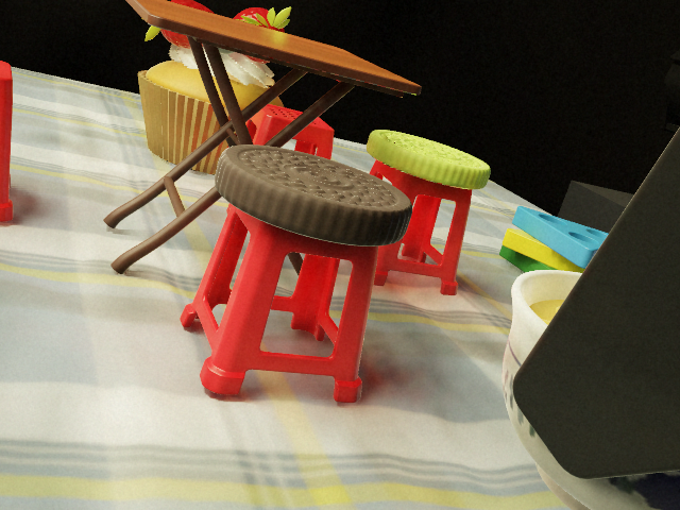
range offset the blue triangle at (559, 240) behind pixel (43, 364) (m) = 0.16
point-to-point distance the light green disc at (432, 163)–the dark brown cookie at (376, 214) (m) = 0.10
distance from the small table at (268, 45) to the blue triangle at (559, 240) (m) = 0.17
sensor-to-dark brown cookie at (376, 214) distance (m) = 0.16
the small table at (268, 45) camera depth (m) = 0.20
